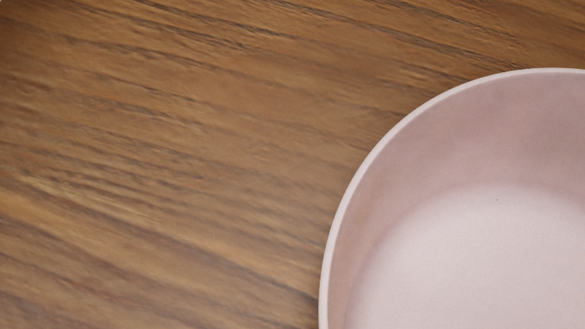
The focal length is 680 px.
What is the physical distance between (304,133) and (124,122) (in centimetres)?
5.2

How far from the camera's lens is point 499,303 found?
0.584 ft

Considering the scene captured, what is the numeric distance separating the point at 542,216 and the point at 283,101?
80mm

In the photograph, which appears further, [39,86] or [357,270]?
[39,86]

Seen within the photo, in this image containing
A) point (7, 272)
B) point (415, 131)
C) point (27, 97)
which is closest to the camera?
point (415, 131)

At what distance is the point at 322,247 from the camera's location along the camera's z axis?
0.18 m

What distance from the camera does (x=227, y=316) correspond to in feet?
0.57

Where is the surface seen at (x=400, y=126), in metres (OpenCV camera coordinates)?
(0.023, -0.008, 0.146)

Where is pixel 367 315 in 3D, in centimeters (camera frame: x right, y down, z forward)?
(1.9, 3.8, 17.2)

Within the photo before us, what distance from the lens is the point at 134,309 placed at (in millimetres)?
171

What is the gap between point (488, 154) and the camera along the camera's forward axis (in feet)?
0.58

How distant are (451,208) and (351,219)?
5.5 cm

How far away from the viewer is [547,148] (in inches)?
6.96

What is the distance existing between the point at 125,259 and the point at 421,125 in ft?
0.27

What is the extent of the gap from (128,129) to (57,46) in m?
0.04

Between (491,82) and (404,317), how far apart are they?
0.06m

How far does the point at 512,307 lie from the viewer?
0.584ft

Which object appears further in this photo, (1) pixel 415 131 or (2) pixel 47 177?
(2) pixel 47 177

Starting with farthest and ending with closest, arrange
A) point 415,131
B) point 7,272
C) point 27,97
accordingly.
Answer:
point 27,97 > point 7,272 > point 415,131

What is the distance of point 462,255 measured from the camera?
183 millimetres

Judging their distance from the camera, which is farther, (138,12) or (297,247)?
(138,12)

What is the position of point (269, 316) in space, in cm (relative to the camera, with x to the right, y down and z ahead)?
(-0.6, 3.9, 17.4)

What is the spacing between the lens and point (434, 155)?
0.17 meters
